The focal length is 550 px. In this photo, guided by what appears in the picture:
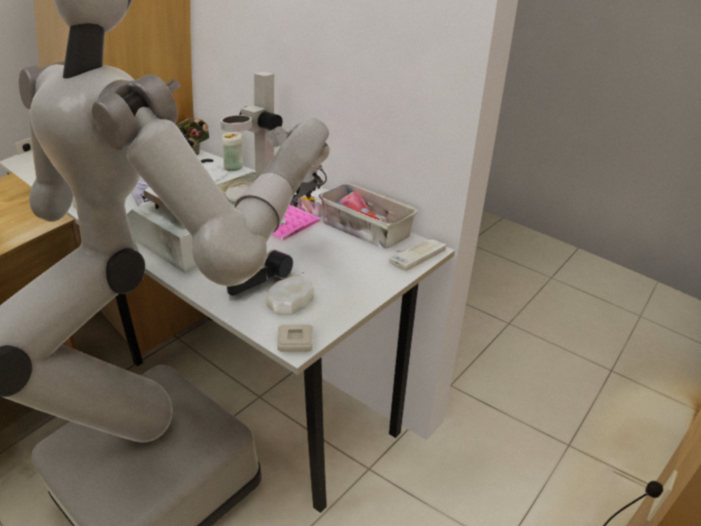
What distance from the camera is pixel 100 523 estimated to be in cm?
121.2

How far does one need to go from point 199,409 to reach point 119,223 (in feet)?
2.217

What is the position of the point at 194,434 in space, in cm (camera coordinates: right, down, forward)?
(-45.5, 47.8, 148.8)

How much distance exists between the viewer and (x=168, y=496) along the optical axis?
1308mm

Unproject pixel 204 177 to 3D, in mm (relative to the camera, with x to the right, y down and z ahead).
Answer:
(-245, -142, 895)

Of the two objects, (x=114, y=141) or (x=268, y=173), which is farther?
(x=268, y=173)

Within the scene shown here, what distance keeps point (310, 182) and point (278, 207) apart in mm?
362

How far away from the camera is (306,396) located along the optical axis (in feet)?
4.340

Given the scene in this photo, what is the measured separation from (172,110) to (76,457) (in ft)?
3.442

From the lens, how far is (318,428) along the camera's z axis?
54.19 inches

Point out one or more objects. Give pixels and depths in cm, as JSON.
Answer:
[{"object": "cream scalloped block", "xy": [285, 302], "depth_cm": 116.0}, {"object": "silver rectangular container", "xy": [374, 202], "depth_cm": 153.7}]

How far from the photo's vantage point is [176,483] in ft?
4.398

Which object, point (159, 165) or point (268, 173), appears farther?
point (268, 173)

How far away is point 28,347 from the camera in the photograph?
101.2 cm

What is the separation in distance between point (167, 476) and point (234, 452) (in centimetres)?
20.2

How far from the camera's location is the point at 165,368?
67.41 inches

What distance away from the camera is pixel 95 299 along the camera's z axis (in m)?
1.128
